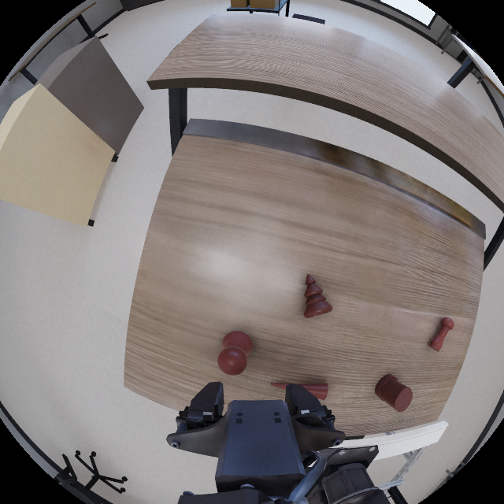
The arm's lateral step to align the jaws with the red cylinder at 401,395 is 195 mm to the right.
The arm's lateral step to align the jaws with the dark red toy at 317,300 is 72 mm to the right.
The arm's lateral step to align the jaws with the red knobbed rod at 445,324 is 311 mm to the right.
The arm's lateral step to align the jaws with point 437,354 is 324 mm to the right.
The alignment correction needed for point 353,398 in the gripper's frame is 149 mm to the right and 95 mm down.
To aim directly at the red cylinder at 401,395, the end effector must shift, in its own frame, down.
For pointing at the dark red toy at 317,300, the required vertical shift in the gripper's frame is up.
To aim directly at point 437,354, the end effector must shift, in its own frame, down.
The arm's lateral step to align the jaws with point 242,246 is 14 mm to the left.
